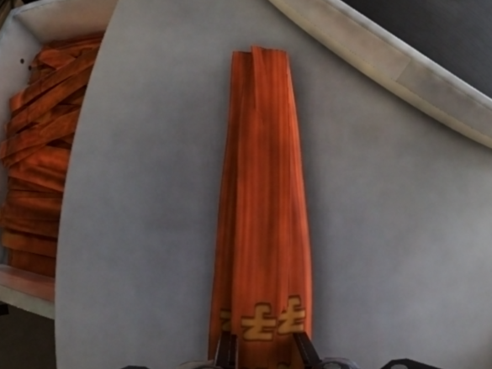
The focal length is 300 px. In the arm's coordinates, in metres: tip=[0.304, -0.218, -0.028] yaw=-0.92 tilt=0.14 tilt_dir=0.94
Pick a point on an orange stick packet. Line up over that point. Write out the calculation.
Orange stick packet: pixel (44, 129)
Where the gripper would land: (261, 337)
Error right in the image ≈ -0.244 m
Error up in the image ≈ 0.165 m
Image right, in the arm's axes = (cos(yaw), sin(yaw)) = (cos(-0.92), sin(-0.92)) = (0.606, -0.796)
Image up, in the arm's axes = (-sin(yaw), cos(yaw)) = (0.796, 0.606)
Move = error right * image right + error up * image up = -0.244 * (0.606, -0.796) + 0.165 * (0.796, 0.606) = (-0.017, 0.294) m
Goal = tip + move = (0.304, -0.218) + (-0.017, 0.294) = (0.287, 0.076) m
Length of the move = sqrt((-0.017)^2 + 0.294^2) = 0.294 m
Lined up before moving (within 0.02 m)? 0.294 >= 0.02, so no
